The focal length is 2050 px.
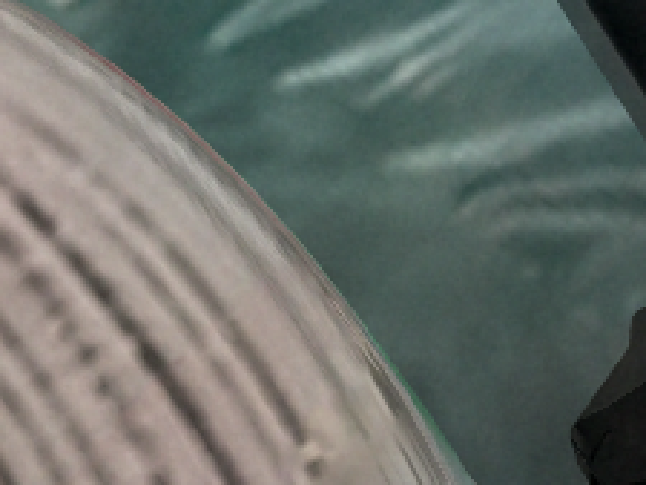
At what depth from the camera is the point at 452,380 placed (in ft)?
1.13

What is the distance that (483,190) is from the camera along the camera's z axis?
13.98 inches

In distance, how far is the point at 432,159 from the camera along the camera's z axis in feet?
1.18

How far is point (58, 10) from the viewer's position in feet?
1.26

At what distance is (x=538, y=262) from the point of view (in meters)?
0.35

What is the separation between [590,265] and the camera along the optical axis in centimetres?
34.7

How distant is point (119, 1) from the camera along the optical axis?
38.3cm

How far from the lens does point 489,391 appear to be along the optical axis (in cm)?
34.4
